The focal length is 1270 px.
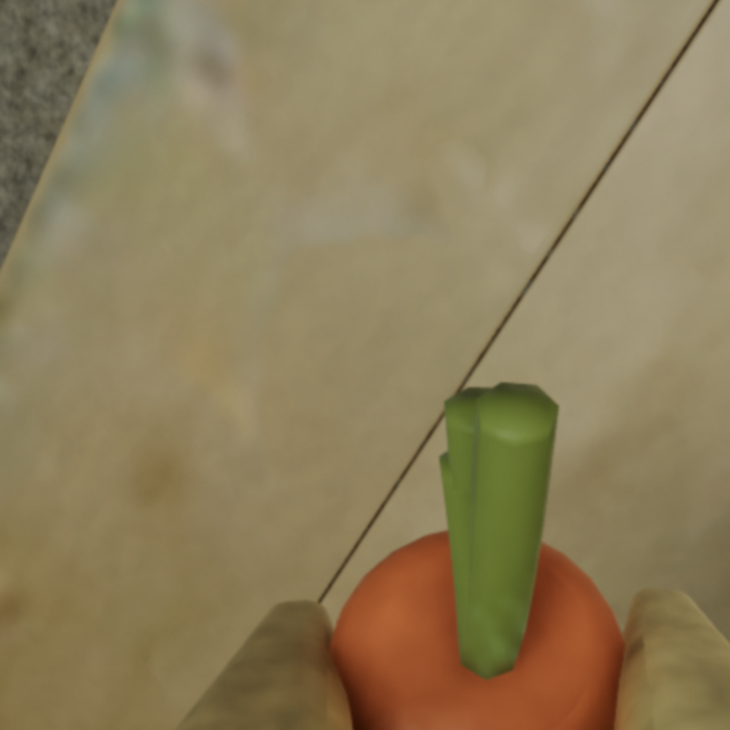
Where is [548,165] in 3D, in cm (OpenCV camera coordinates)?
(5.0, -5.4, 34.4)

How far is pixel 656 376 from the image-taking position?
34.3 cm

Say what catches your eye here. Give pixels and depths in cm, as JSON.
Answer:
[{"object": "orange carrot", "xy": [502, 629], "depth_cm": 11.7}]

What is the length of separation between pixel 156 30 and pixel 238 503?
0.482 feet

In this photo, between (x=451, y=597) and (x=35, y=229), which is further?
(x=35, y=229)

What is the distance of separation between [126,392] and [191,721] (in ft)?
1.017

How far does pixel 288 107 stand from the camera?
0.373 meters

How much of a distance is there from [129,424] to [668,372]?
18.1 cm

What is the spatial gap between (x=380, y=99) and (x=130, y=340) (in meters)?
0.118

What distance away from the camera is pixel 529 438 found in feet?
0.322

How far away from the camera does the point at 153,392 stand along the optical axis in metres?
0.417

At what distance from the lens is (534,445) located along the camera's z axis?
9.9 centimetres

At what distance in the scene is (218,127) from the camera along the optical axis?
38.5 cm

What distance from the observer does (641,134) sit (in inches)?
13.03

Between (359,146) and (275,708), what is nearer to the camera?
(275,708)

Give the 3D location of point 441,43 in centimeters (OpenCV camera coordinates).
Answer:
(2.1, -8.7, 34.9)

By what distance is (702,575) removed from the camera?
35.0 cm
